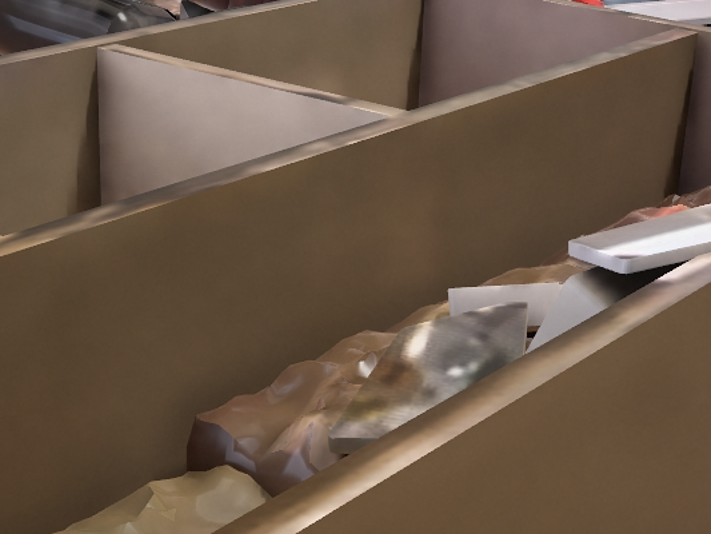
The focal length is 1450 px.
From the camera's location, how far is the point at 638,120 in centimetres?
44.5

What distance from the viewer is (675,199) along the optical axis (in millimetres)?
443

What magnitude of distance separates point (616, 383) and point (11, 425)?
11.4 centimetres

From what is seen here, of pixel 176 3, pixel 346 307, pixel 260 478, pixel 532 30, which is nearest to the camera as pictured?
pixel 260 478

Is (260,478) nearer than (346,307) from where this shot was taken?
Yes

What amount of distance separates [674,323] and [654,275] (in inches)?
1.39

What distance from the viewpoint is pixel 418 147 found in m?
0.356

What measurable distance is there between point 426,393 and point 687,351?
5.7cm

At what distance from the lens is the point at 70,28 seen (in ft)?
1.609

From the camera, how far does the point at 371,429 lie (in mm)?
283

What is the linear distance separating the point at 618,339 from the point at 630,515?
4.1 cm

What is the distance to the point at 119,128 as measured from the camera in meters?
0.411

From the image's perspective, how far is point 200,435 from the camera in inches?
11.93

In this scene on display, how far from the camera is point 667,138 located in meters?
0.464

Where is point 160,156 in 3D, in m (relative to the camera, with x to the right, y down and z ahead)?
(-0.054, -0.031, 0.405)

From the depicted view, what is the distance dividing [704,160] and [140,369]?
24.1cm

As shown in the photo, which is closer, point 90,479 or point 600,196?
point 90,479

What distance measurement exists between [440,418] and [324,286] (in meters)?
0.133

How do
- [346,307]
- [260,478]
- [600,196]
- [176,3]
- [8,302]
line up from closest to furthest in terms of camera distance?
[8,302] → [260,478] → [346,307] → [600,196] → [176,3]

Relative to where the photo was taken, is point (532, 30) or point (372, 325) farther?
point (532, 30)

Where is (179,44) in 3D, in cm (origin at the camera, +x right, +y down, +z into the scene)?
(-5.2, -6.6, 43.2)

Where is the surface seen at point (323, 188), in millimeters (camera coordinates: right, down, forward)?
(-7, -18, 331)

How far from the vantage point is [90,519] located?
11.08 inches
